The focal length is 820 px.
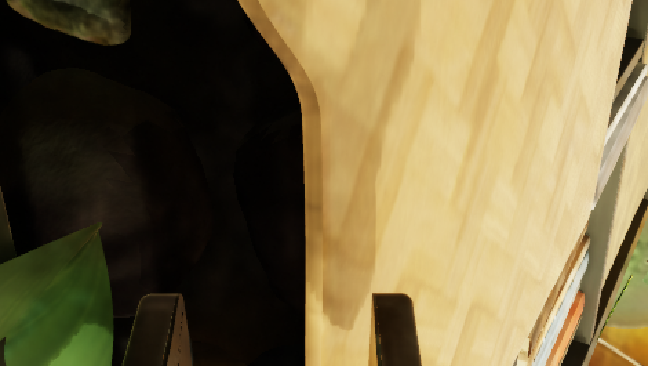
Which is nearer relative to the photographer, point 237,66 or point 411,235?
point 411,235

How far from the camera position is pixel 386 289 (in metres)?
0.168

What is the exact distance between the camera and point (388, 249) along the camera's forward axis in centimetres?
16.2

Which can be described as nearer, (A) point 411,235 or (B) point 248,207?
(A) point 411,235

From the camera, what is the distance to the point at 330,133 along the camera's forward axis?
0.415ft

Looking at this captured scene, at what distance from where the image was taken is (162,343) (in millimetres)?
129

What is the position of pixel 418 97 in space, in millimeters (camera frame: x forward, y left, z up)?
(158, -18, 16)

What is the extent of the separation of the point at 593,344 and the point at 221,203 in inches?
29.34

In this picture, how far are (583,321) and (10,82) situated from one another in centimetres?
72.6

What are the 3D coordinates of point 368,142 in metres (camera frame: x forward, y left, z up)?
(0.142, -0.008, 0.007)

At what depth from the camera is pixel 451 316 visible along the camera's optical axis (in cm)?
22.0

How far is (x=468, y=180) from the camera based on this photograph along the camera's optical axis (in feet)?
0.664

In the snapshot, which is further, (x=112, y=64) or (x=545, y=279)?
(x=545, y=279)

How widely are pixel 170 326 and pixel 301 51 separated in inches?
2.00

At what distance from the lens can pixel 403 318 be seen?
5.30 inches

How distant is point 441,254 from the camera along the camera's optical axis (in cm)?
19.7

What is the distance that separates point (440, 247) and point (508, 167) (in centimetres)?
5.2

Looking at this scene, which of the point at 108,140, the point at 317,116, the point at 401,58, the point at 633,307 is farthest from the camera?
the point at 633,307

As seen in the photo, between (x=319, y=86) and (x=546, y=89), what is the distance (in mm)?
155

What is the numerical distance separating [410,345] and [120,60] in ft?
0.635

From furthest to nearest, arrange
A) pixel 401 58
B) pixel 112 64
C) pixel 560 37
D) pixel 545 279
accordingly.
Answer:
1. pixel 545 279
2. pixel 112 64
3. pixel 560 37
4. pixel 401 58

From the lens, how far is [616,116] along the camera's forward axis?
2.132ft

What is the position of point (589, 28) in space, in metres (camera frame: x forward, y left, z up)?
(0.299, -0.096, 0.056)
